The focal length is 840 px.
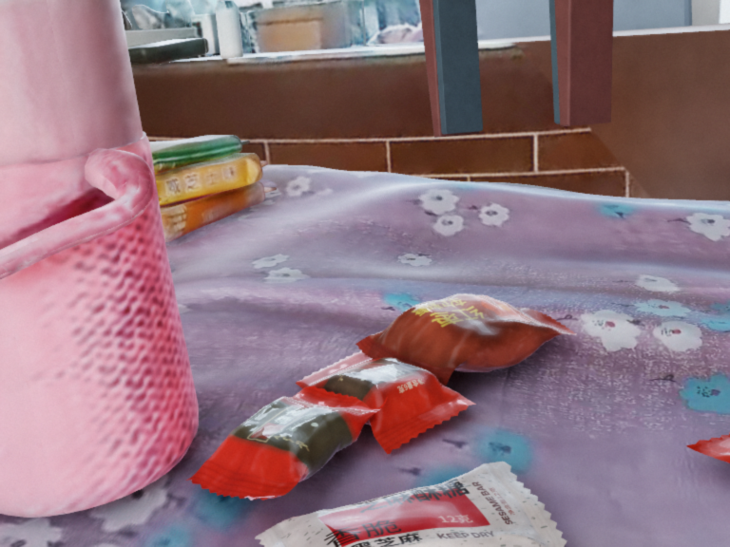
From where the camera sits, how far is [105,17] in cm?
22.5

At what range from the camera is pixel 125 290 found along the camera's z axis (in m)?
0.235

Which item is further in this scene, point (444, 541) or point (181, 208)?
point (181, 208)

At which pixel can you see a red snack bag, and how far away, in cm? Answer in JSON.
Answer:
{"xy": [502, 344], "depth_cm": 31.4}

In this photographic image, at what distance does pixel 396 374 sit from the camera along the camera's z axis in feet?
0.964

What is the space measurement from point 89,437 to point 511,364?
0.519 feet

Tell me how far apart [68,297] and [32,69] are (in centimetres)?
5.9

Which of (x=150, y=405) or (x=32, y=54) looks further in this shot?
(x=150, y=405)

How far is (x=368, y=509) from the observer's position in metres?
0.218

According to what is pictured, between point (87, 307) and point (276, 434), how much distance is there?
0.069m

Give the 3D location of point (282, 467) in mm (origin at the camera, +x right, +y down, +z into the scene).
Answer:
(-24, 57, 245)

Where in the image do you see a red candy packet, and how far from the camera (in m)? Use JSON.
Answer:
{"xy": [391, 424], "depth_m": 0.278}

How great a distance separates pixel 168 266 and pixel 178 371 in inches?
1.29

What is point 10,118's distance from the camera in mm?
210

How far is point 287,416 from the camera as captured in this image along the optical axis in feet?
0.879

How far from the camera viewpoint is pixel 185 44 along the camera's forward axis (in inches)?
55.02

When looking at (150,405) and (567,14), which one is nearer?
(150,405)

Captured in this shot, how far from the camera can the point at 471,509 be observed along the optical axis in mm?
218

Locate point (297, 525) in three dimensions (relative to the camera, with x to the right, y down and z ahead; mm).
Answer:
(-18, 66, 220)
